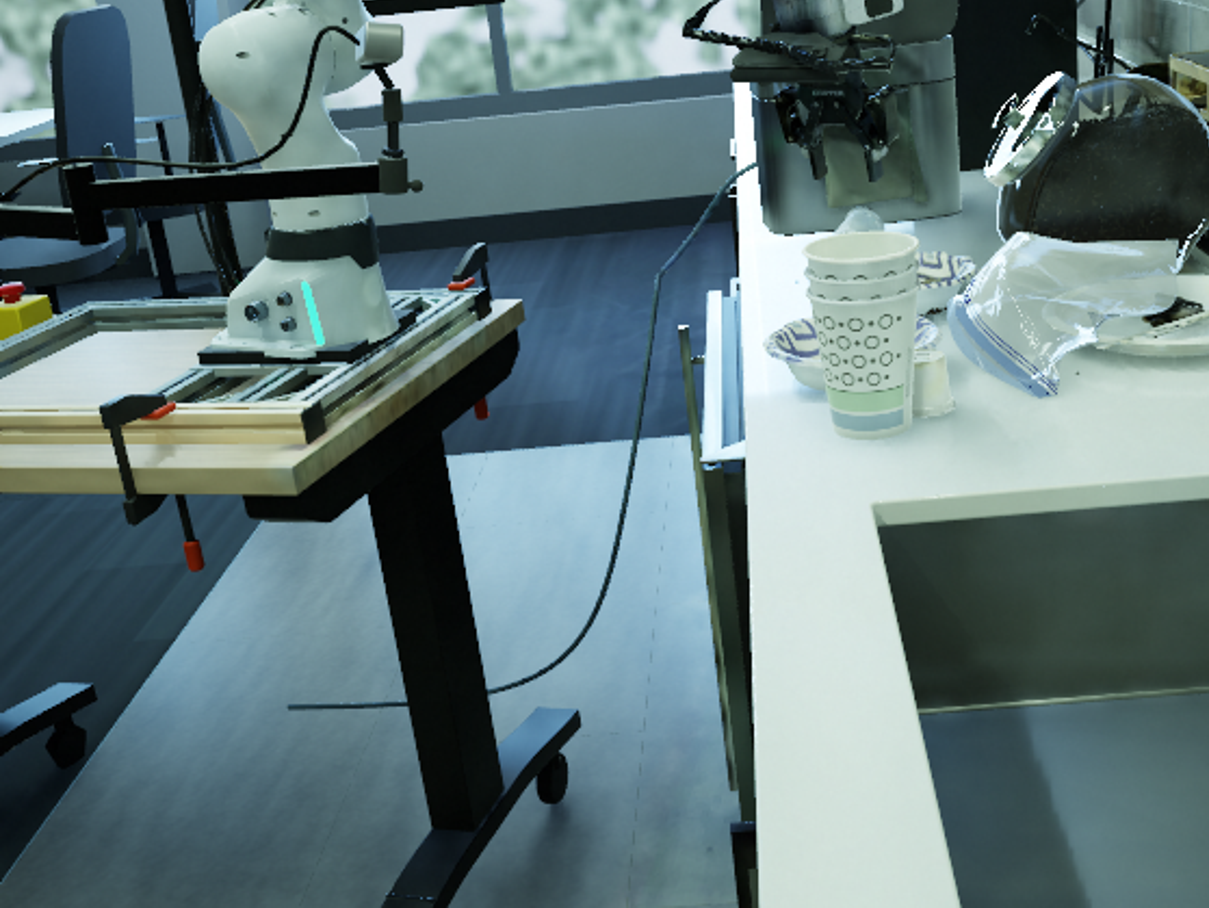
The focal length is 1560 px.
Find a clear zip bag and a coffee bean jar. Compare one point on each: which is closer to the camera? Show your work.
Clear zip bag: pixel (1021, 295), depth: about 131.7 cm
Coffee bean jar: pixel (1127, 174), depth: about 151.6 cm
Compare the depths: 131.7 < 151.6
Closer to the camera: clear zip bag
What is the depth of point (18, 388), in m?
1.995
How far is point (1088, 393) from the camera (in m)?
1.260
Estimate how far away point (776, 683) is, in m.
0.861
